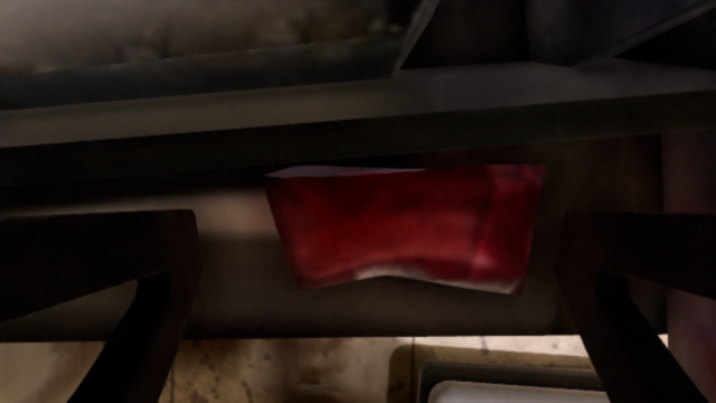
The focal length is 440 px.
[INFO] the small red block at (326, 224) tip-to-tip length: 4.5cm
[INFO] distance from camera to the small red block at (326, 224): 7.4cm
